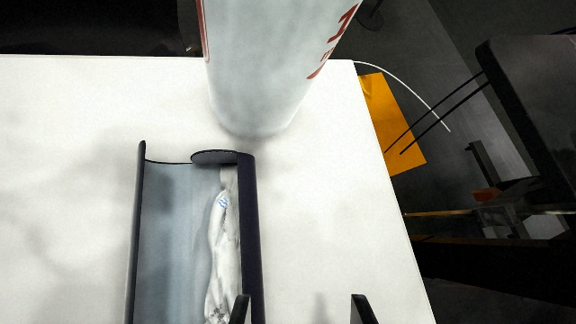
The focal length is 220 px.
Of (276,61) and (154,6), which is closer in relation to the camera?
(276,61)

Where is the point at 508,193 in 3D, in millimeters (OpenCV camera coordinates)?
(279, 39, 275)

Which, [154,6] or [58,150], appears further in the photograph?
[154,6]

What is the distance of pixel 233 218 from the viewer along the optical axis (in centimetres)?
18.9

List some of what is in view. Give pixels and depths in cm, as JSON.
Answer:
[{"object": "glasses case", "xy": [175, 276], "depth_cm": 17.2}]

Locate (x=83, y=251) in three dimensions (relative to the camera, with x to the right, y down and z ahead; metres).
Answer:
(-0.155, 0.068, 0.164)

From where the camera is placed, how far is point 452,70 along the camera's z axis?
152.4 centimetres

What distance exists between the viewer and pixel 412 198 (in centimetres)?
113.0

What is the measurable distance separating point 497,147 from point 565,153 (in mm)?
1611

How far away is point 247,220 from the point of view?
0.574 feet

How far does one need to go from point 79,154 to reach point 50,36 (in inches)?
19.27

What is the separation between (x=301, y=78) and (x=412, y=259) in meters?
0.222

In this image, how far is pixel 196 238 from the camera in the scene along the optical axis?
0.604ft

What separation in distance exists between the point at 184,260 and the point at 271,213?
0.268 ft

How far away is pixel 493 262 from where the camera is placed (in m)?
0.354

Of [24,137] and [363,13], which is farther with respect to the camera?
[363,13]

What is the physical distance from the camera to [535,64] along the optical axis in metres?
0.257

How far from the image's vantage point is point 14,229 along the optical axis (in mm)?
158
